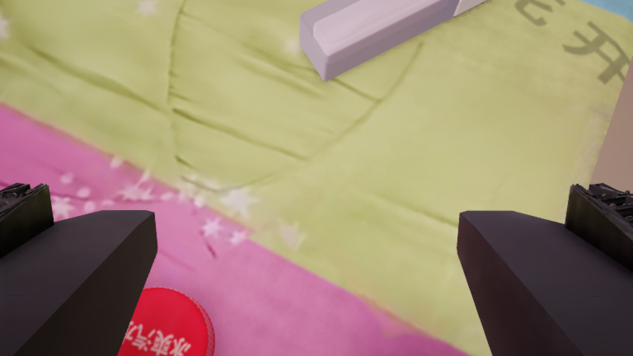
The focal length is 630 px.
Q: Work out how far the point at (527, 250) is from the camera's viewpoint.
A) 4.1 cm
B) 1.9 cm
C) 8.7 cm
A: C) 8.7 cm
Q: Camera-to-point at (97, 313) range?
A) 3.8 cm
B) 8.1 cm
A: B) 8.1 cm
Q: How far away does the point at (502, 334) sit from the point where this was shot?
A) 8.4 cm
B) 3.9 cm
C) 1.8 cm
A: A) 8.4 cm
